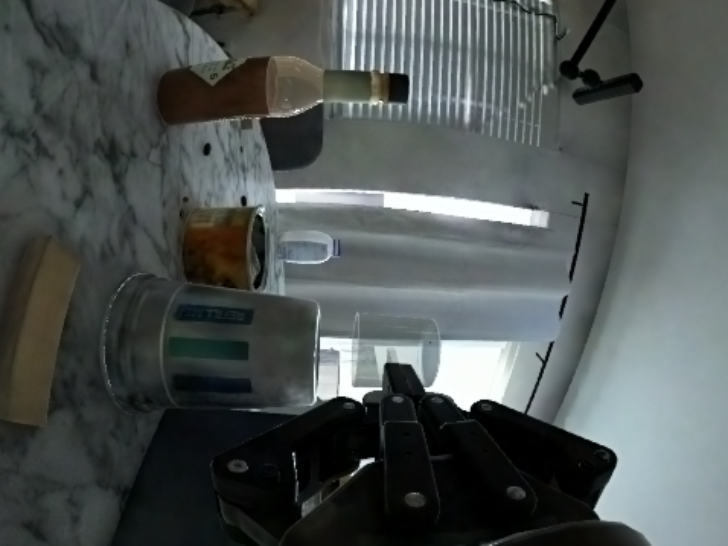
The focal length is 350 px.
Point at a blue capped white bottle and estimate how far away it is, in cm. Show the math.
Position in the image: (323, 247)
Opposite edges: (277, 247), (333, 247)
Size in pixels = 333 - 277 = 56 px
Real size: about 12.1 cm
Distance = focal length * real size / size in pixels = 350 * 12.1 / 56 = 75.6 cm
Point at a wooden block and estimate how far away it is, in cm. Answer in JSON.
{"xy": [41, 282], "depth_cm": 10.5}
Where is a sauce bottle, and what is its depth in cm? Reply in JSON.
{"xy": [224, 90], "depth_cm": 18.9}
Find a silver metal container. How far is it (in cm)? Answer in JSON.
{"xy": [210, 336], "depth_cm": 17.6}
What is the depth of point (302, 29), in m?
1.260
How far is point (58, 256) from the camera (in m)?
0.114
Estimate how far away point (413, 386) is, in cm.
14.0
